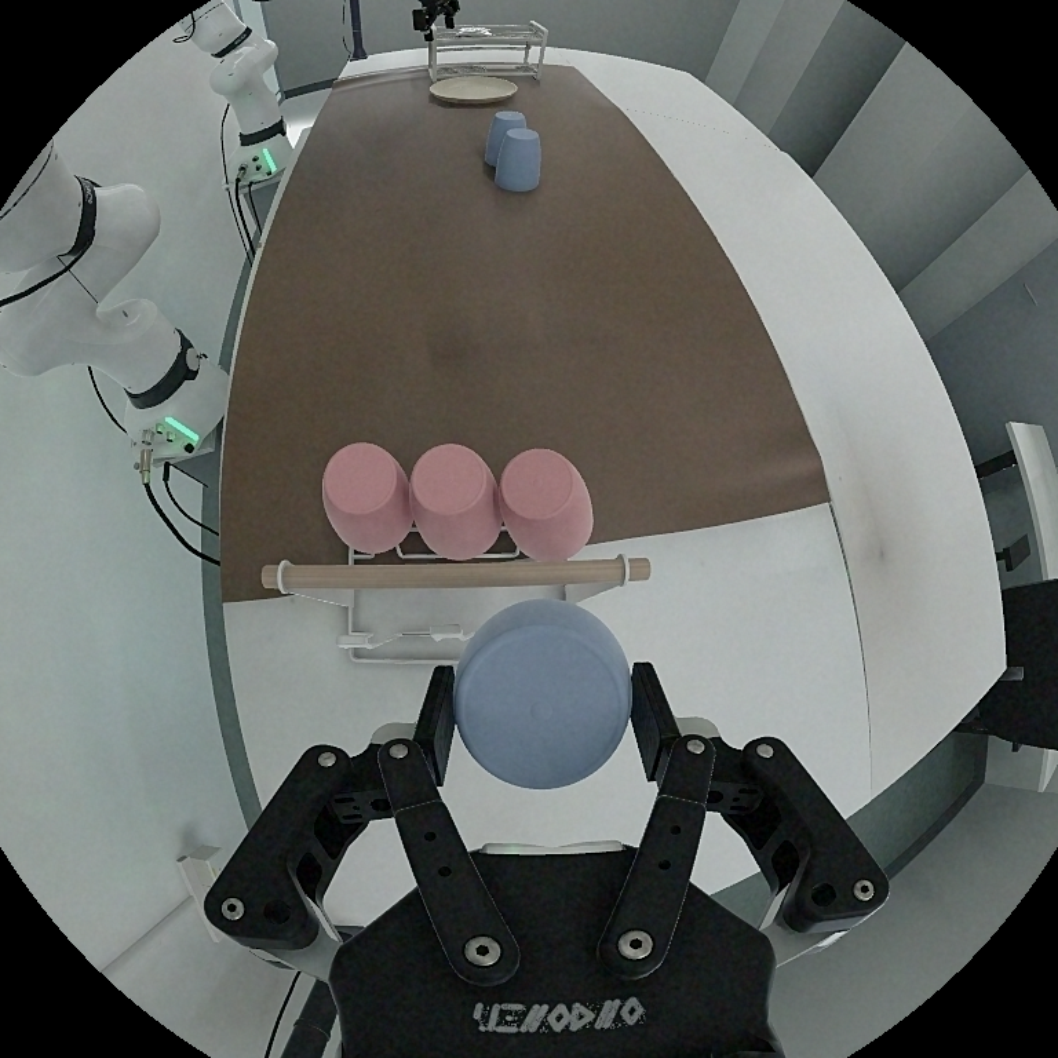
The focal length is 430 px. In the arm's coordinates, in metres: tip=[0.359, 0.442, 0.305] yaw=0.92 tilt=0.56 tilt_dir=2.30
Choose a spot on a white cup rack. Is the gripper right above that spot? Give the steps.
White cup rack: pixel (313, 583)
Where the gripper would land: (502, 643)
Error right in the picture: about -0.126 m
Error up in the picture: about 0.040 m
Picture right, in the arm's axes = (cos(yaw), sin(yaw)) = (cos(0.92), sin(0.92)) = (0.606, 0.796)
Picture up, in the arm's axes = (-sin(yaw), cos(yaw)) = (-0.796, 0.606)
Move = error right * picture right + error up * picture up = -0.126 * (0.606, 0.796) + 0.040 * (-0.796, 0.606) = (-0.108, -0.076) m
Target = tip + move = (0.359, 0.442) + (-0.108, -0.076) = (0.251, 0.366) m
Distance to move = sqrt((-0.108)^2 + (-0.076)^2) = 0.132 m
Lined up (within 0.02 m)? 0.132 >= 0.02, so no
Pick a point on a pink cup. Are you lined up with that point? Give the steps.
Pink cup: pixel (562, 503)
Where the gripper would land: (502, 643)
Error right in the picture: about 0.032 m
Error up in the picture: about 0.100 m
Picture right, in the arm's axes = (cos(yaw), sin(yaw)) = (cos(0.92), sin(0.92)) = (0.606, 0.796)
Picture up, in the arm's axes = (-sin(yaw), cos(yaw)) = (-0.796, 0.606)
Move = error right * picture right + error up * picture up = 0.032 * (0.606, 0.796) + 0.100 * (-0.796, 0.606) = (-0.060, 0.086) m
Target = tip + move = (0.359, 0.442) + (-0.060, 0.086) = (0.299, 0.528) m
Distance to move = sqrt((-0.060)^2 + 0.086^2) = 0.105 m
Lined up (within 0.02 m)? 0.105 >= 0.02, so no
